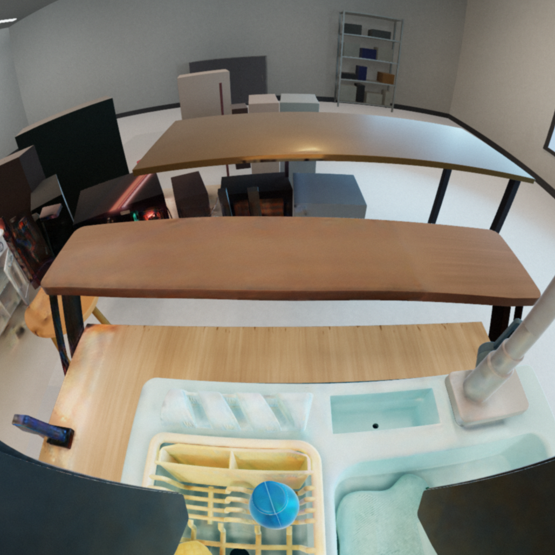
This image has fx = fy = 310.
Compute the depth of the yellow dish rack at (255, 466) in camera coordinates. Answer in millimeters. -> 210 mm
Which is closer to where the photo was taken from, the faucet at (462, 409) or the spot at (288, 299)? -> the faucet at (462, 409)
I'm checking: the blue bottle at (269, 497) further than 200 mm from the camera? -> no
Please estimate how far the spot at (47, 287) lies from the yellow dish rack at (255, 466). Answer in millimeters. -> 329 mm
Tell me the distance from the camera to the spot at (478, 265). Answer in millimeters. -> 334 mm
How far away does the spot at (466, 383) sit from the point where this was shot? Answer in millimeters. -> 216 mm
